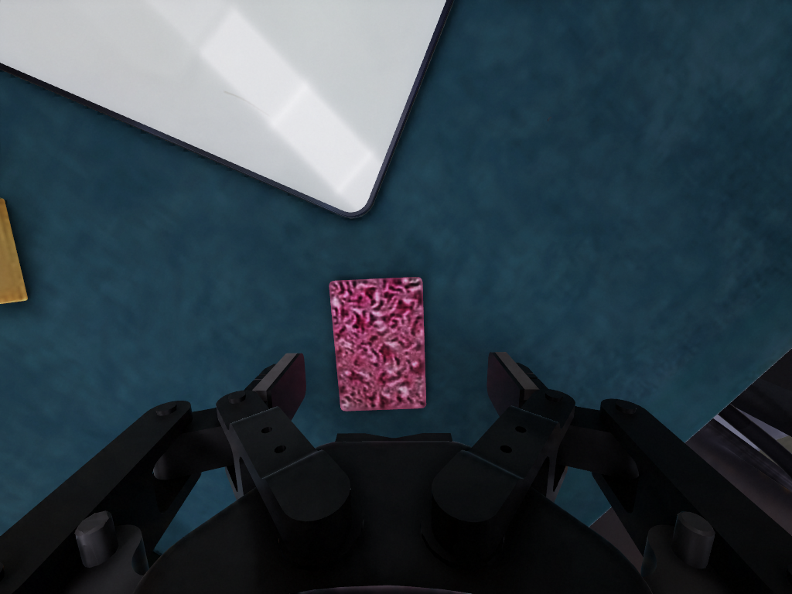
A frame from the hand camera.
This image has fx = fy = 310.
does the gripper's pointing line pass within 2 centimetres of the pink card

Yes

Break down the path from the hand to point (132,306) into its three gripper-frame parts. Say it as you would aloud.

Left by seventeen centimetres, up by two centimetres, forward by five centimetres

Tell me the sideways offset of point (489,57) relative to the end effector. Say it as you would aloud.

Right by five centimetres

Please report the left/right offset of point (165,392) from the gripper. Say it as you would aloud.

Left by fifteen centimetres

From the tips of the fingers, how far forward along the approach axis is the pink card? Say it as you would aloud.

Four centimetres

